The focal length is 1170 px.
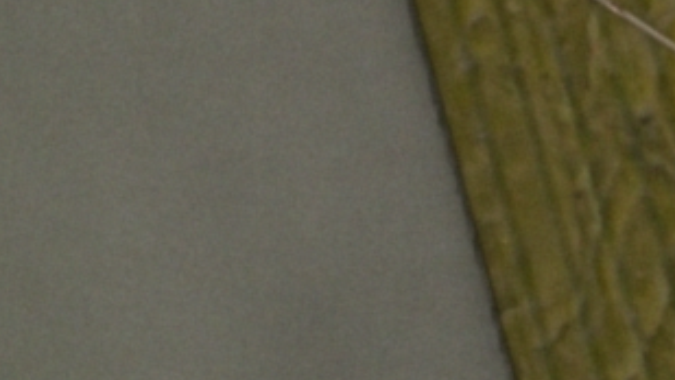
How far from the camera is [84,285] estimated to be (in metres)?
0.595

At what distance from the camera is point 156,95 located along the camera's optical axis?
68.2 cm

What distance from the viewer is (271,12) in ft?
2.667

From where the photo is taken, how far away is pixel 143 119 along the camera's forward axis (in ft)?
2.188

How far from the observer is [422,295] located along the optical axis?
35.08 inches

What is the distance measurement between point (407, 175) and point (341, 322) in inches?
6.94

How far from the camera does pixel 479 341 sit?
3.127 ft

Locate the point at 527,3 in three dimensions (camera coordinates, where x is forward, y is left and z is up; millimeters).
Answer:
(936, -155, 152)

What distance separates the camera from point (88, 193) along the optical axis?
2.017ft

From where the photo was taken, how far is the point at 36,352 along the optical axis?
0.558m

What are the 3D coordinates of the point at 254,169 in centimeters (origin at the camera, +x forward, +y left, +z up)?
(74.6, 5.2, 1.3)

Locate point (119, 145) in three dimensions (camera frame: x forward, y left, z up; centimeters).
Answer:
(64.4, 11.7, 2.4)

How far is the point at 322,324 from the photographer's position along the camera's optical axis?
30.12 inches
